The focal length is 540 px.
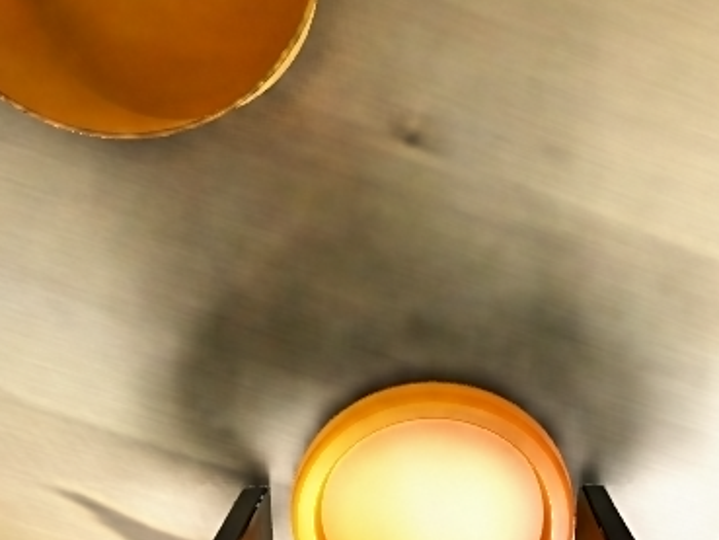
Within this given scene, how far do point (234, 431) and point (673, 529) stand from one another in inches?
5.02

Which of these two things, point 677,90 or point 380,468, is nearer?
point 677,90

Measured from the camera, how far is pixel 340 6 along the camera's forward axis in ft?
0.420

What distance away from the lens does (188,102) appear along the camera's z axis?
0.135m

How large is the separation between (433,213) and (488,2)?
5.0cm

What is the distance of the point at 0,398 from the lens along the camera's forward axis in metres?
0.159

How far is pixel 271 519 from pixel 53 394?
0.224 feet

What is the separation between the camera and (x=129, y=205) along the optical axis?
0.471 ft

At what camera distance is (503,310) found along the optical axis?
0.138 metres

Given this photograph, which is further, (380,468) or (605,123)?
(380,468)

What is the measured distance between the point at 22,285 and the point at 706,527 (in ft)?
0.651

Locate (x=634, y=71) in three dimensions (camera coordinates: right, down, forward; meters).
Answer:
(0.066, -0.047, 0.122)

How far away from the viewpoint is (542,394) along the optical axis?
14.1cm

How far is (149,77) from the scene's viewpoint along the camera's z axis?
0.135 metres

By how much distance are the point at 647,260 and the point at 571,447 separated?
0.181ft

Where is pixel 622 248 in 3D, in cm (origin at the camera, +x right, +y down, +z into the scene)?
(6.7, -0.6, 13.1)

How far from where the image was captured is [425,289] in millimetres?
139

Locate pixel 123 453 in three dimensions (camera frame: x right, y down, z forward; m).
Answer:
(-0.064, 0.051, 0.159)

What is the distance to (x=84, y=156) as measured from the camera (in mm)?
142

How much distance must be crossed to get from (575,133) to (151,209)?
0.107 meters
